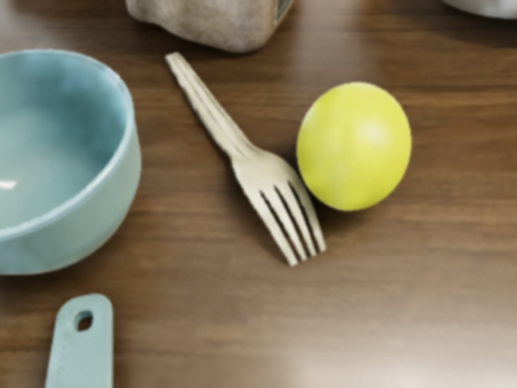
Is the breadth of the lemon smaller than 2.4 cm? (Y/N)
N.

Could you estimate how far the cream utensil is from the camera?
18.1 cm.

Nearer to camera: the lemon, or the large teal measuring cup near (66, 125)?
The lemon.

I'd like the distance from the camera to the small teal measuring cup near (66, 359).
14.2 cm.

